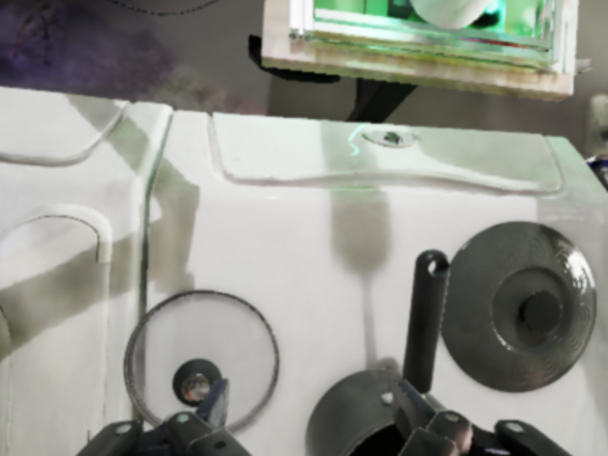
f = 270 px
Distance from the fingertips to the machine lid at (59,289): 13.1 inches.
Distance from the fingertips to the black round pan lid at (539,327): 14.5 inches.
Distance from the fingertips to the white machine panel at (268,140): 13.6 inches.
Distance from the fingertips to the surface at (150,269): 10.8 inches.
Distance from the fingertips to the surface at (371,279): 9.4 inches.
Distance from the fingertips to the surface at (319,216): 9.5 inches.
